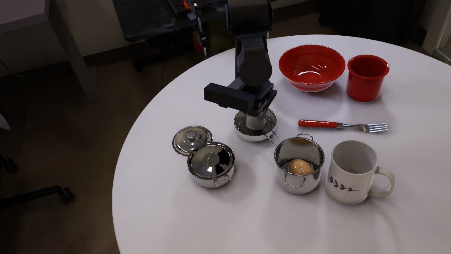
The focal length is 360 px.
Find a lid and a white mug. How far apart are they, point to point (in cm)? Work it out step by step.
Lid: pixel (203, 158), depth ≈ 74.4 cm
White mug: pixel (344, 176), depth ≈ 63.0 cm
Gap in the image plane ≈ 25.6 cm
Depth gap = 74.4 - 63.0 = 11.4 cm
Distance = √(gap in the image plane² + depth gap²) = √(25.6² + 11.4²) = 28.0 cm
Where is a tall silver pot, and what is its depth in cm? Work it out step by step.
Pixel: (308, 181)
Edges: (275, 165), (324, 161)
Apparent span = √((324 - 275)² + (165 - 161)²) = 49 px
Real span ≈ 9.1 cm
Depth = focal length × real span / apparent span = 360 × 9.1 / 49 = 66.9 cm
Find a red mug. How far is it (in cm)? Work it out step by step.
Pixel: (358, 80)
Edges: (365, 102), (369, 54)
Apparent span = √((369 - 365)² + (102 - 54)²) = 48 px
Real span ≈ 11.4 cm
Depth = focal length × real span / apparent span = 360 × 11.4 / 48 = 85.5 cm
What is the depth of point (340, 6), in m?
2.139
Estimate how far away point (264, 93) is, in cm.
70.8
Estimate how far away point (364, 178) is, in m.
0.622
